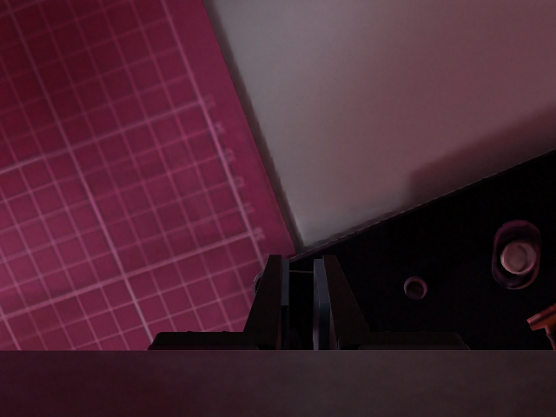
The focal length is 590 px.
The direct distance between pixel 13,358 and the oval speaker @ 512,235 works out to 0.164 meters.
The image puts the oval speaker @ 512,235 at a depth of 0.208 meters.
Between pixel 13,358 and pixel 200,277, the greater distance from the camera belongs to pixel 200,277.
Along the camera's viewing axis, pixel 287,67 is 0.207 meters out.
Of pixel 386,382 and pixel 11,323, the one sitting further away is pixel 11,323.
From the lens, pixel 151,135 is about 0.213 meters away.
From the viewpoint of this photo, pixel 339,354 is 0.115 meters away.
